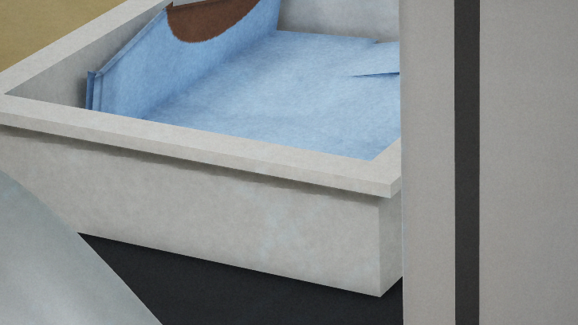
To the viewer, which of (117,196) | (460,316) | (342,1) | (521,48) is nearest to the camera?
(521,48)

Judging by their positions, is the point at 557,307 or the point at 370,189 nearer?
the point at 557,307

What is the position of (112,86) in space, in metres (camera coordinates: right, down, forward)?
(-0.107, -0.046, 1.262)

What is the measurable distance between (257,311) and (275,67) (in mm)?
312

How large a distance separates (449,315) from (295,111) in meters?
0.799

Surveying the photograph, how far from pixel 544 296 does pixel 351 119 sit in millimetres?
782

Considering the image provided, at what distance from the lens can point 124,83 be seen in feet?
4.185

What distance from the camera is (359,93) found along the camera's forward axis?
1.308 meters

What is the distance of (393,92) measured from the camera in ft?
4.245

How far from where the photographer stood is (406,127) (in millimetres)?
495

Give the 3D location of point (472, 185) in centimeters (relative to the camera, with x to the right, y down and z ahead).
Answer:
(4.3, 0.6, 49.3)

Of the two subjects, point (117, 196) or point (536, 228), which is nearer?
point (536, 228)

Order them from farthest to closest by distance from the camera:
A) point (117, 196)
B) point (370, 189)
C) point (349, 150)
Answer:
point (349, 150), point (117, 196), point (370, 189)

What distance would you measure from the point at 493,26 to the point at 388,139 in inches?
30.46

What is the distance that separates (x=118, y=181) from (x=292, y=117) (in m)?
0.173

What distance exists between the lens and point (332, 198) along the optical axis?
3.592 feet

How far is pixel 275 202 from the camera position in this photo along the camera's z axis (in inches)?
43.85

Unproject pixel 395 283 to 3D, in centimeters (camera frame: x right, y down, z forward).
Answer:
(5.7, 6.5, 112.0)

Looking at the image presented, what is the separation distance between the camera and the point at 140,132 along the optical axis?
113.0 centimetres

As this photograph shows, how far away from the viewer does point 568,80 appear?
473mm

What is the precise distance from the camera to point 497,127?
48.5cm

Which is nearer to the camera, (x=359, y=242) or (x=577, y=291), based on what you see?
(x=577, y=291)

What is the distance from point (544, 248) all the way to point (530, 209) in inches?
0.40
